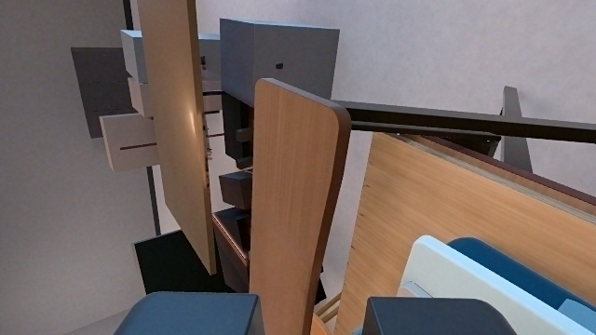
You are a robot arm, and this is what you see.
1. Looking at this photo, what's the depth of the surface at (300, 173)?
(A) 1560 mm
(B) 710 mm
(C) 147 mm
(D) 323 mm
(D) 323 mm
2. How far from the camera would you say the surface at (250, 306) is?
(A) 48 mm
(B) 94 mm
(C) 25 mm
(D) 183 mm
(A) 48 mm
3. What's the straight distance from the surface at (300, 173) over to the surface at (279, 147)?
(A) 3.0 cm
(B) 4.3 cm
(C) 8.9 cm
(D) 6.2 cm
(B) 4.3 cm
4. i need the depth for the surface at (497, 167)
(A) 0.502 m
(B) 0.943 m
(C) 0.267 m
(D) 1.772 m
(C) 0.267 m
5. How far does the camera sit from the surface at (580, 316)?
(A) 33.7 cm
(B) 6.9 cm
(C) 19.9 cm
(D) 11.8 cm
(C) 19.9 cm
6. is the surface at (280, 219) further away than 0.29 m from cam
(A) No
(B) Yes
(B) Yes
